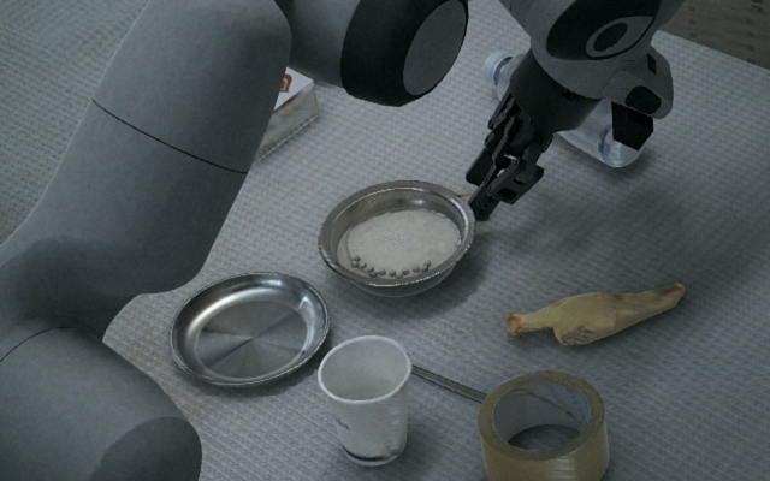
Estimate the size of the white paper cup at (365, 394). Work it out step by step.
Real span ≈ 10.5 cm
Edge pixels: (365, 335), (365, 465)
Span in the image = 465 − 335 = 130 px
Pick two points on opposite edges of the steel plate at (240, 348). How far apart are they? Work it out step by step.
Real span ≈ 14.1 cm
Edge pixels: (169, 349), (329, 309)
Span in the image = √((329 − 169)² + (349 − 309)²) = 165 px
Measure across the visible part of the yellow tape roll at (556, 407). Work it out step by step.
Real span ≈ 10.0 cm
Edge pixels: (478, 425), (606, 425)
Span in the image = 606 − 478 = 128 px
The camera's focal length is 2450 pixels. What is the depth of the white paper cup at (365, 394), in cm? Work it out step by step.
Distance from the camera = focal length × real span ÷ span in the image = 2450 × 10.5 ÷ 130 = 197.9 cm
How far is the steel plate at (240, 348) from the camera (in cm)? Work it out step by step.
Distance from the camera = focal length × real span ÷ span in the image = 2450 × 14.1 ÷ 165 = 209.4 cm
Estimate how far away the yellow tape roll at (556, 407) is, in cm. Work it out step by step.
Distance from the camera = focal length × real span ÷ span in the image = 2450 × 10.0 ÷ 128 = 191.4 cm
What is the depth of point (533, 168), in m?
2.076
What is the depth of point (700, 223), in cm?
214.8
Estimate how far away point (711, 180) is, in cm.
218.8
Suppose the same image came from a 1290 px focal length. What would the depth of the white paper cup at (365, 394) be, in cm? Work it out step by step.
Distance from the camera = focal length × real span ÷ span in the image = 1290 × 10.5 ÷ 130 = 104.2 cm
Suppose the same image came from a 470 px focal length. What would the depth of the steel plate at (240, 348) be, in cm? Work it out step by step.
Distance from the camera = focal length × real span ÷ span in the image = 470 × 14.1 ÷ 165 = 40.2 cm
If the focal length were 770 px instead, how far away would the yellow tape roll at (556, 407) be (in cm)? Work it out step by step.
Distance from the camera = focal length × real span ÷ span in the image = 770 × 10.0 ÷ 128 = 60.2 cm
